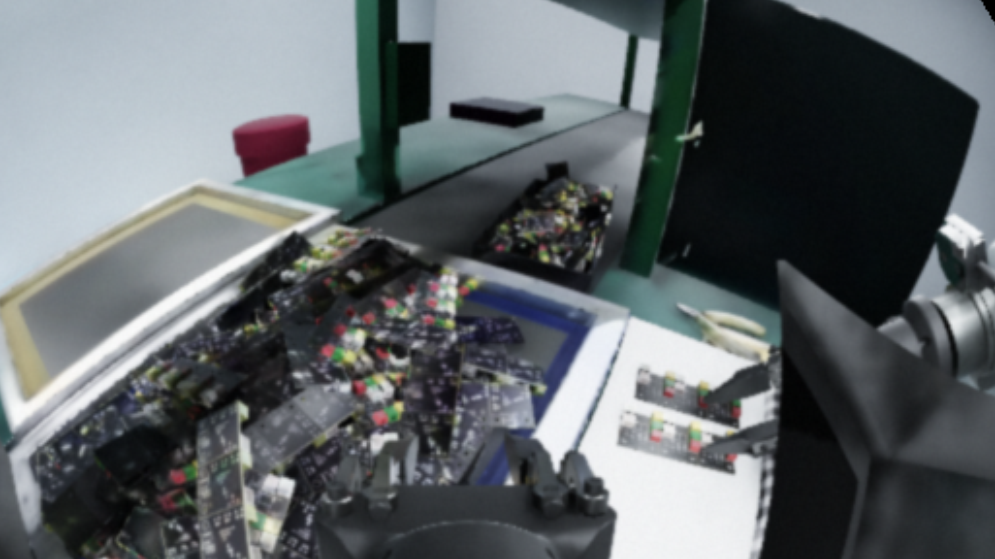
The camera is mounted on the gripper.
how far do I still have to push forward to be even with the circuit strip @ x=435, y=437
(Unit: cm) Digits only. 5.5
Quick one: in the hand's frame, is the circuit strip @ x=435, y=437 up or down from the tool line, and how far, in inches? down 0.6
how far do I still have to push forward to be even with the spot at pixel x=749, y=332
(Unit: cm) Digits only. 21.3
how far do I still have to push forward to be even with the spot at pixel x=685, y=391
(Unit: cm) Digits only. 12.1
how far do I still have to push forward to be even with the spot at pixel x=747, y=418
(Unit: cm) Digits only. 9.3
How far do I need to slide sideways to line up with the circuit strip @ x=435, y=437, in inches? left 0.7
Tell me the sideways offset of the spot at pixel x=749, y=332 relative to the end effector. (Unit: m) right 0.356
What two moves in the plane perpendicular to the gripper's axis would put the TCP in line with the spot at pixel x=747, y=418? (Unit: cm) right 26.5; down 2.4
